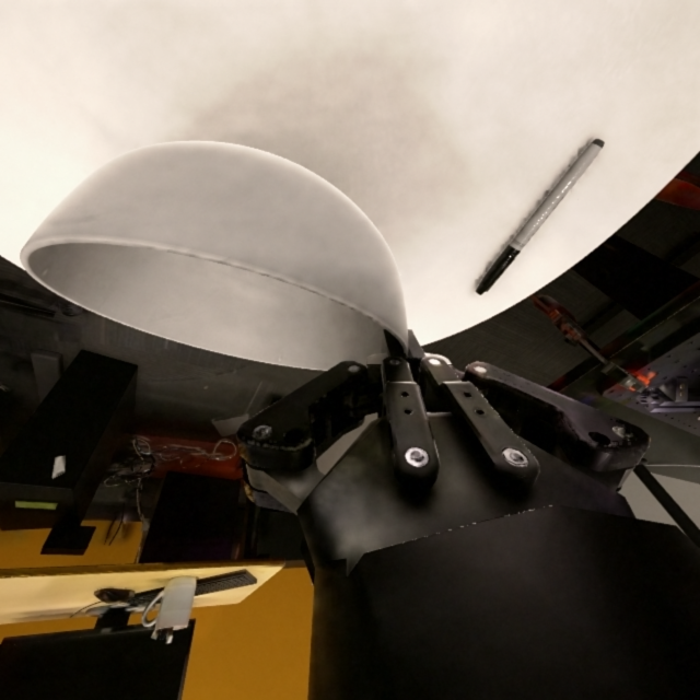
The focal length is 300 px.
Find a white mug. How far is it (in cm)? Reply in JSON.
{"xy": [185, 590], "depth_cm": 92.2}
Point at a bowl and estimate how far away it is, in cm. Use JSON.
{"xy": [246, 248], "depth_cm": 8.1}
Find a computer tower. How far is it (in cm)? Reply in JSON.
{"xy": [67, 450], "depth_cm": 94.5}
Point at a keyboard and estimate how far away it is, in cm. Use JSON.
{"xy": [224, 583], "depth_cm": 103.2}
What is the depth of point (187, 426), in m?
1.601
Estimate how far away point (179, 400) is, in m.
1.453
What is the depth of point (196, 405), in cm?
149.1
